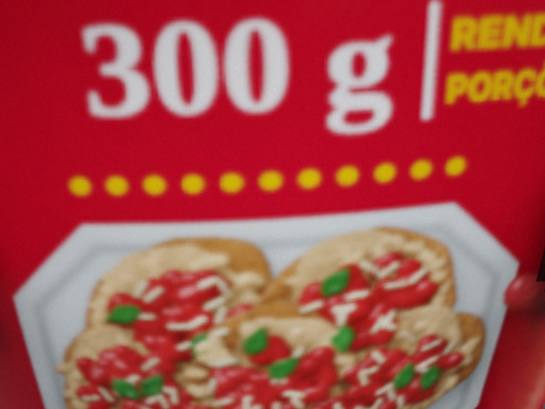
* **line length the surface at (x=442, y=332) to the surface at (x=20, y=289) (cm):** 5.2
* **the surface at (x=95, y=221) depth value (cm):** 6.2
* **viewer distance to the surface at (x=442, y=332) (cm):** 7.2
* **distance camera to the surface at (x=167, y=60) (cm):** 5.5
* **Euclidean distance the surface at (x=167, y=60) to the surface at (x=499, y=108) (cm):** 3.5
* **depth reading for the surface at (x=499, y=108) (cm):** 6.0
